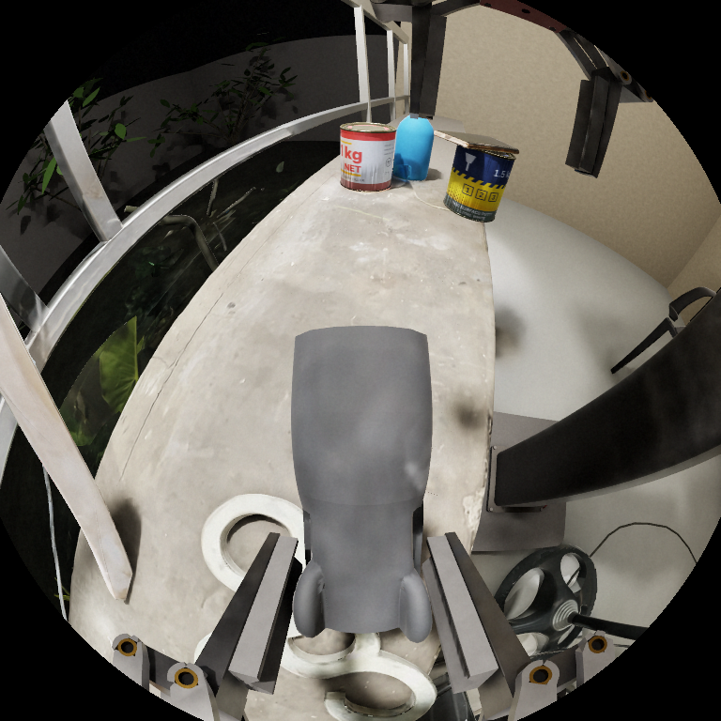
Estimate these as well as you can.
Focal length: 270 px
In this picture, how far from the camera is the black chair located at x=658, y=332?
Approx. 61.1 centimeters.

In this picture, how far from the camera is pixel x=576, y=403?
Approx. 82.7 centimeters.

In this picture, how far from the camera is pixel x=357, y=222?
Approx. 40.0 centimeters.

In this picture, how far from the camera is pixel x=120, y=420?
Approx. 21.7 centimeters.

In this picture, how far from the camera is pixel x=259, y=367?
Approx. 25.9 centimeters.

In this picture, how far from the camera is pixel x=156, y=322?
Approx. 118.7 centimeters.

